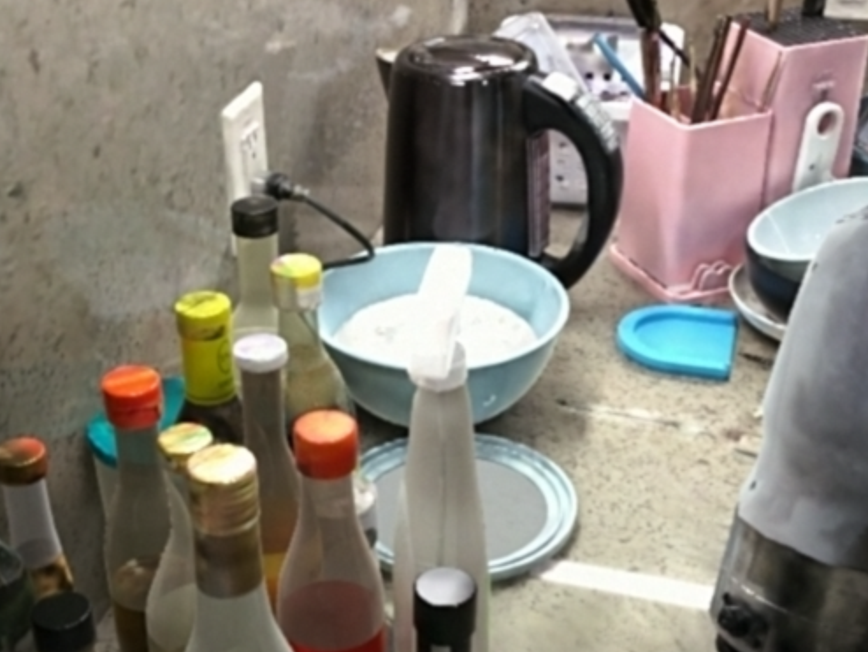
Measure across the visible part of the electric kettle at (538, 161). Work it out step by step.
Actual size ≈ 20.7 cm
Endpoints: (385, 166), (623, 159)
Apparent size = √((623 - 385)² + (166 - 159)²) = 238 px
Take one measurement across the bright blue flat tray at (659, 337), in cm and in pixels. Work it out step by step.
Actual size ≈ 10.2 cm
Endpoints: (618, 332), (732, 346)
Apparent size = √((732 - 618)² + (346 - 332)²) = 115 px
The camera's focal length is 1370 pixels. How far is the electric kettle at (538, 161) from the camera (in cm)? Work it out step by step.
Distance = focal length · actual size / apparent size = 1370 · 20.7 / 238 = 119.2 cm
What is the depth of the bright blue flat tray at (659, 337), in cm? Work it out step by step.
Distance = focal length · actual size / apparent size = 1370 · 10.2 / 115 = 121.5 cm
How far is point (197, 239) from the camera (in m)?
0.992
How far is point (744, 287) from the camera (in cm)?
128.8
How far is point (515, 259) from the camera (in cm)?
117.1
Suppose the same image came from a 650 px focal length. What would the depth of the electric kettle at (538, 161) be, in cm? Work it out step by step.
Distance = focal length · actual size / apparent size = 650 · 20.7 / 238 = 56.5 cm
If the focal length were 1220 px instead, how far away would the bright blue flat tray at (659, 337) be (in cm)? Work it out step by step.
Distance = focal length · actual size / apparent size = 1220 · 10.2 / 115 = 108.2 cm
